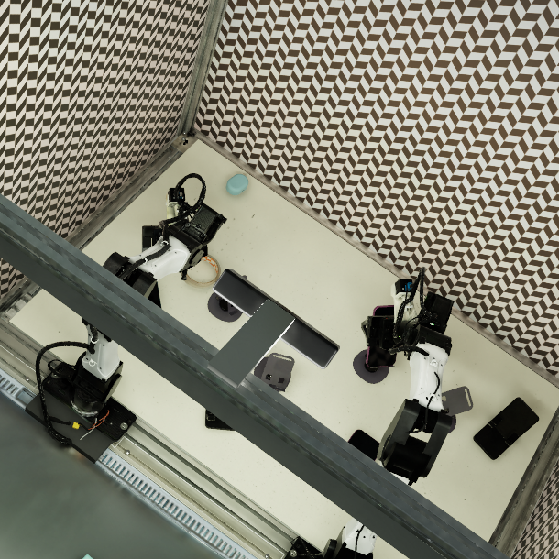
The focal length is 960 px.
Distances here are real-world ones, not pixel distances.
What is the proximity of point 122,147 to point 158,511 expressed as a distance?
2.739 ft

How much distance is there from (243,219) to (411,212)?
408 millimetres

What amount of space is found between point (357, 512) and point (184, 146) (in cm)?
154.0

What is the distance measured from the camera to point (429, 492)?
2073mm

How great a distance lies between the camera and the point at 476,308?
7.671 ft

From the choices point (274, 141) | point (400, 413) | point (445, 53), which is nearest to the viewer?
point (400, 413)

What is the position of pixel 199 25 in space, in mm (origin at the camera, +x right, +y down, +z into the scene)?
(-180, -572, 2156)

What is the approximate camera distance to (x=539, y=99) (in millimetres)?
1850

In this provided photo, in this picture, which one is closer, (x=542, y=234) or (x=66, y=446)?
(x=66, y=446)

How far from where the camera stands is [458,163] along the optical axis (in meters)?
2.072

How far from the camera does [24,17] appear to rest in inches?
58.39

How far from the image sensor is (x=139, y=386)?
2034 millimetres

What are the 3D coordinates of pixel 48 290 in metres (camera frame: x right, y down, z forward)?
(-0.266, 0.012, 1.102)

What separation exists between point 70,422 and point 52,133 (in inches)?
22.77

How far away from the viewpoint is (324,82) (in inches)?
83.73

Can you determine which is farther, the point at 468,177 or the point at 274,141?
the point at 274,141

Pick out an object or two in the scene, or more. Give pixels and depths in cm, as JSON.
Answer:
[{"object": "round dark phone stand", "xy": [373, 375], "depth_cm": 219.0}, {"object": "black folding phone stand", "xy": [509, 419], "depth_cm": 212.8}]

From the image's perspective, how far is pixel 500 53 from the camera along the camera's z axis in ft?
6.006
